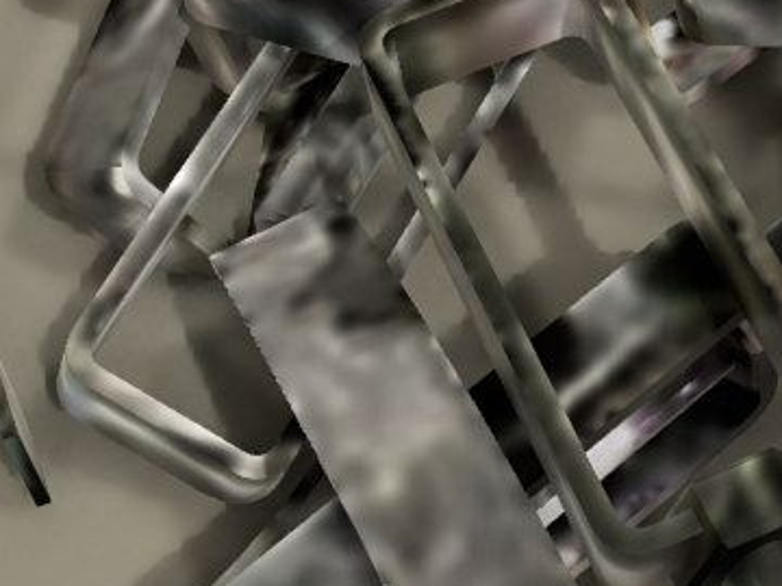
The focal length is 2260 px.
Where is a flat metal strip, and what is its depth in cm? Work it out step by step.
Position in the image: (485, 530)
Opposite edges: (342, 503), (488, 425)
Size in pixels = sqrt((488 - 342)**2 + (503 - 425)**2) = 166 px
True size ~ 1.7 cm
Distance = focal length * true size / size in pixels = 2260 * 1.7 / 166 = 23.1 cm
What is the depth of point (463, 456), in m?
0.229
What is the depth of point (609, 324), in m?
0.242
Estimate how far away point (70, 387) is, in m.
0.260
